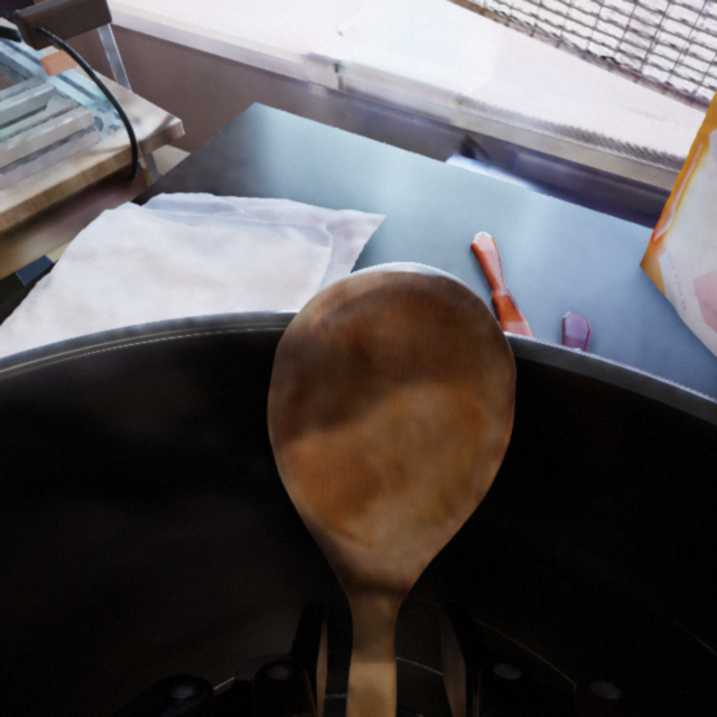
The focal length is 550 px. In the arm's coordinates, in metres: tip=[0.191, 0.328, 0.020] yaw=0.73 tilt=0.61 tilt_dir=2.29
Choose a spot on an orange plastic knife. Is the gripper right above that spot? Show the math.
Orange plastic knife: at (509, 320)
Going straight down, the gripper lands at: (383, 638)
Offset right in the picture ≈ 0.120 m
Offset up in the picture ≈ 0.267 m
Picture right, in the arm's axes = (cos(yaw), sin(yaw)) = (cos(0.73), sin(0.73)) = (0.745, 0.667)
Picture up, in the arm's axes = (-sin(yaw), cos(yaw)) = (-0.667, 0.745)
Move = offset right × picture right + offset up × picture up = 0.120 × (0.745, 0.667) + 0.267 × (-0.667, 0.745) = (-0.089, 0.279) m
Target = tip + move = (0.191, 0.328) + (-0.089, 0.279) = (0.102, 0.607) m
Length of the move = √((-0.089)² + 0.279²) = 0.293 m
Lined up (within 0.02 m)? 0.293 ≥ 0.02, so no
